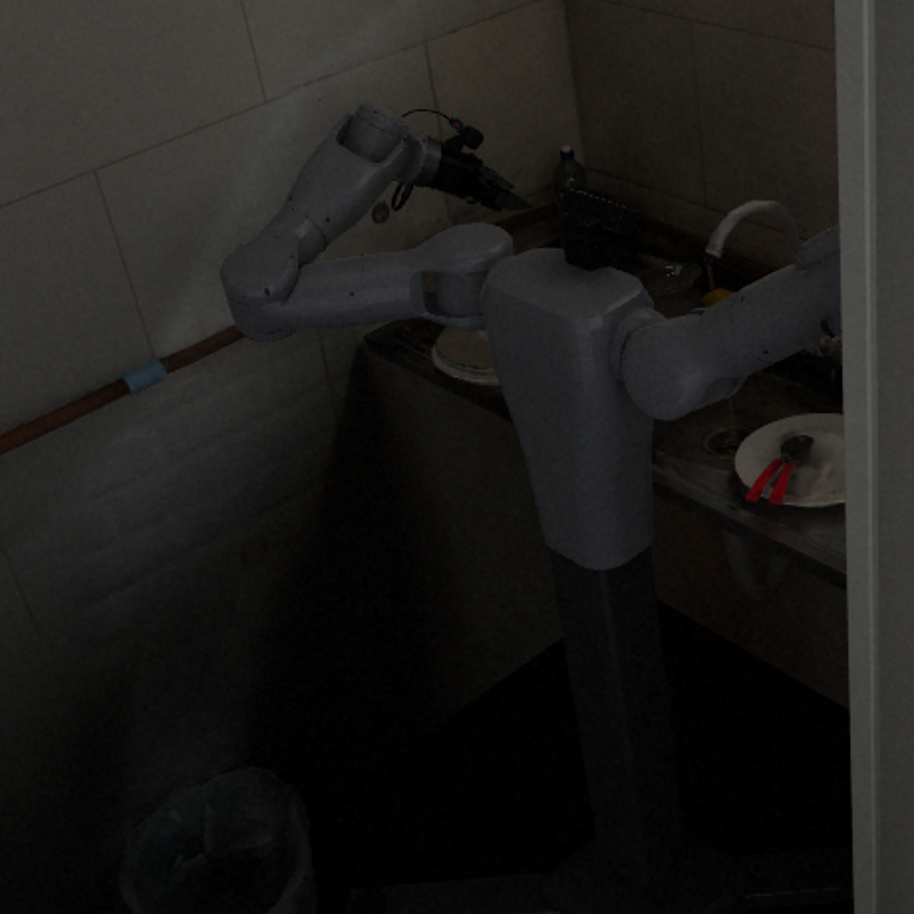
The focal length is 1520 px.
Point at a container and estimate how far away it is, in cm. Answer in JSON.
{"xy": [231, 881], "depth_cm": 262.3}
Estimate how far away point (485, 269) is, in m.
2.008
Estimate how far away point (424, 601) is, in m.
2.976
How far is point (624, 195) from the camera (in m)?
2.817
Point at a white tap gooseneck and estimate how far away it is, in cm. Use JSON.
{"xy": [791, 239], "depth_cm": 233.6}
